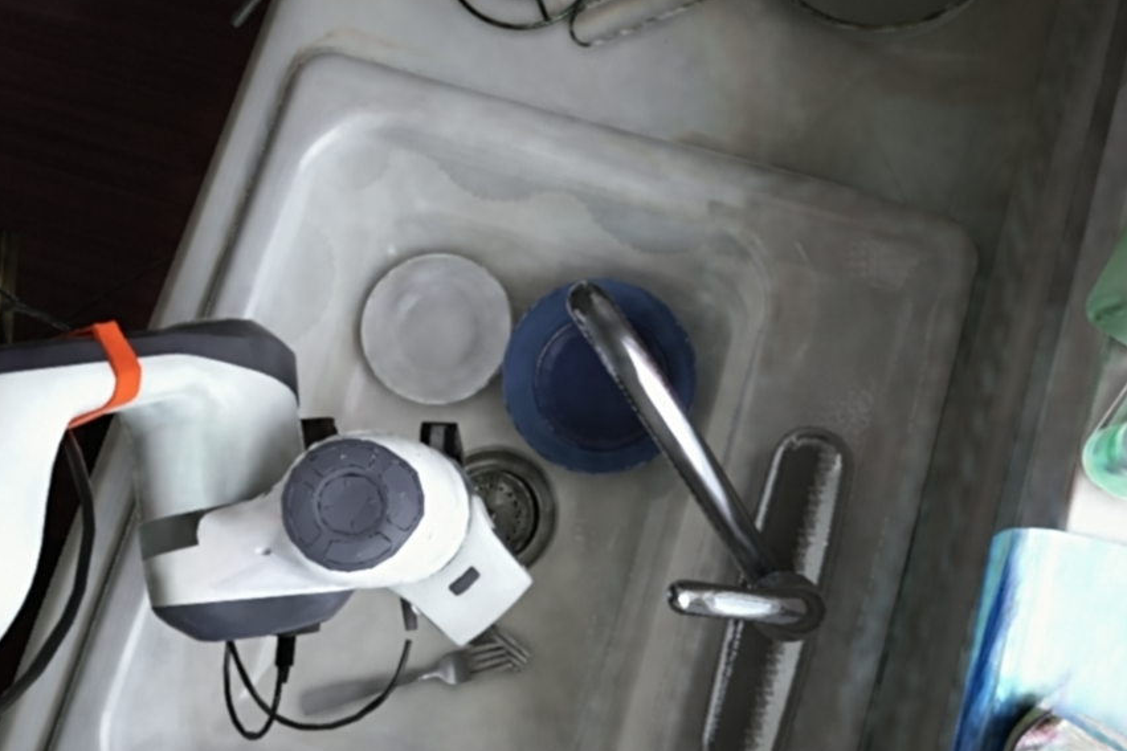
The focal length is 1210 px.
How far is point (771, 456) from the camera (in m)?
0.886
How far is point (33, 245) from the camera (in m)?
1.907
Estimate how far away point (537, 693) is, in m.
1.051
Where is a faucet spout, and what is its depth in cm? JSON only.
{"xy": [670, 424], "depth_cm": 76.3}
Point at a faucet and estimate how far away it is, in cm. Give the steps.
Location: (742, 689)
Edge pixels: (708, 692), (795, 713)
Apparent size = √((795 - 708)² + (713 - 692)²) = 89 px
Real size ≈ 6.2 cm
Distance = focal length · real size / apparent size = 1210 · 6.2 / 89 = 84.3 cm
